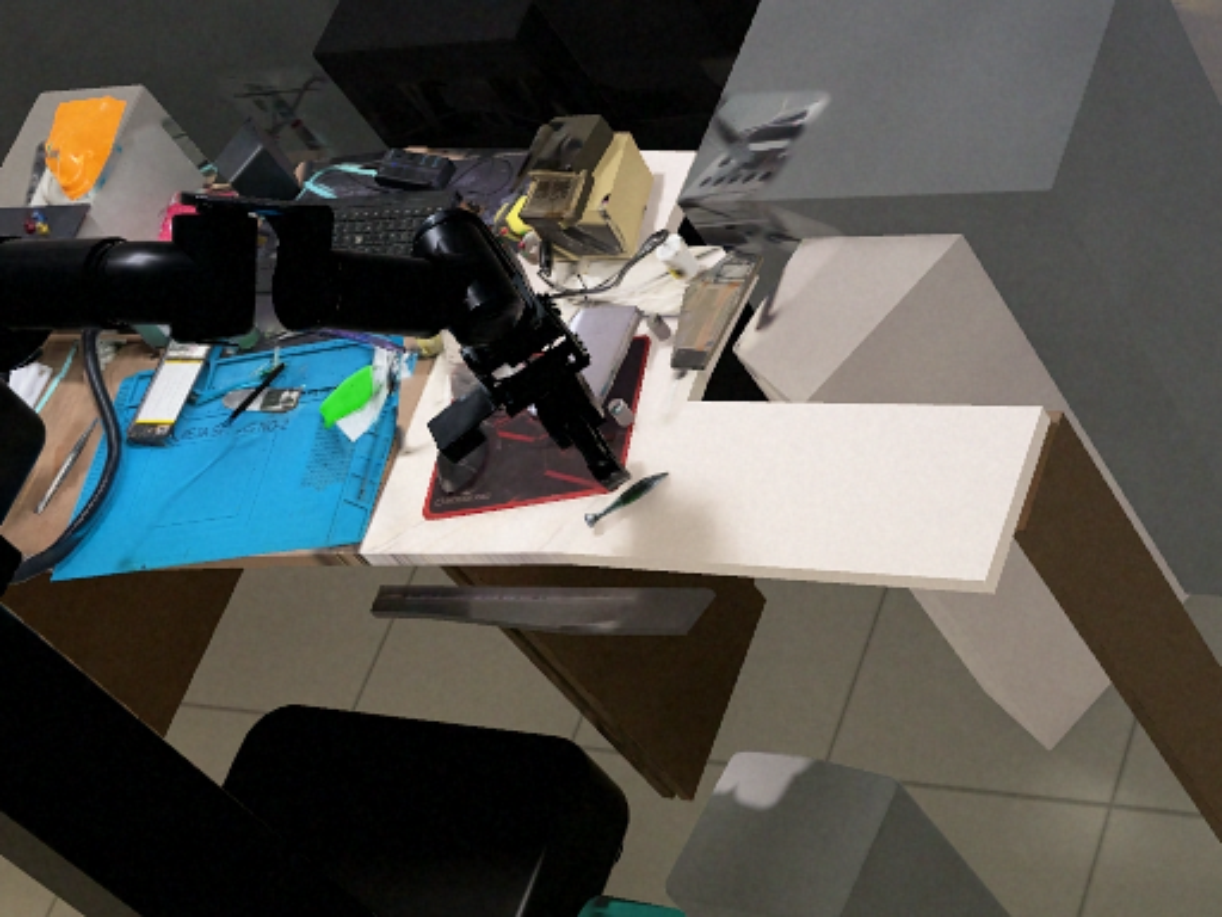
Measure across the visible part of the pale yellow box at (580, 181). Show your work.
True size ~ 16.6 cm
Edges: (565, 117), (598, 259)
Size in pixels = sqrt((598 - 565)**2 + (259 - 117)**2) = 146 px
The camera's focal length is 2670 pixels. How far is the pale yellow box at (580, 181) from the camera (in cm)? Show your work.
Distance = focal length * true size / size in pixels = 2670 * 16.6 / 146 = 303.6 cm
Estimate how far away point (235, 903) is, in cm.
312.7
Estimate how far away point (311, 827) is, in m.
3.485
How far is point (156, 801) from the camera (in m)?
3.016
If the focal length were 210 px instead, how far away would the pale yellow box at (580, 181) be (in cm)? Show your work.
Distance = focal length * true size / size in pixels = 210 * 16.6 / 146 = 23.9 cm
